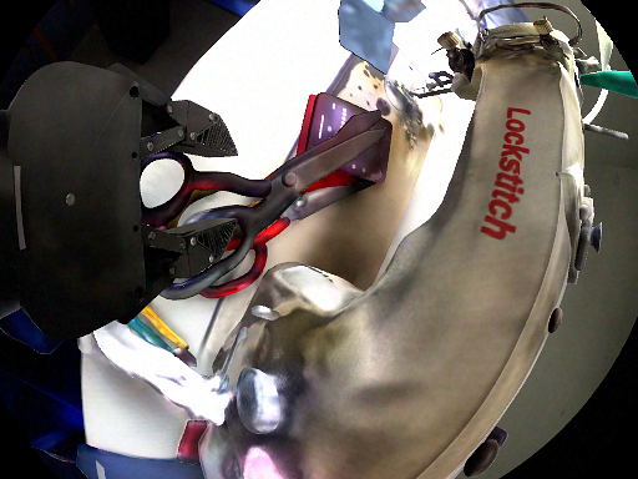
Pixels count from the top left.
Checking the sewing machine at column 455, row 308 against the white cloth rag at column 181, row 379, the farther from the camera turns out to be the white cloth rag.
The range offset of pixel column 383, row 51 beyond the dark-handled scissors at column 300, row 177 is 3 in.
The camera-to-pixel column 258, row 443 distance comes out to 5 in.
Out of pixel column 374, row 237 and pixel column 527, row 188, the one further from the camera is pixel column 374, row 237.
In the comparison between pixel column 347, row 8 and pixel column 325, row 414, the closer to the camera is pixel column 325, row 414.
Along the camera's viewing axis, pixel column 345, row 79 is 11 in out.
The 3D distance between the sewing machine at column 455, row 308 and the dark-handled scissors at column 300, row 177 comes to 6 in.
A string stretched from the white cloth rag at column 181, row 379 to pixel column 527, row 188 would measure 12 in.
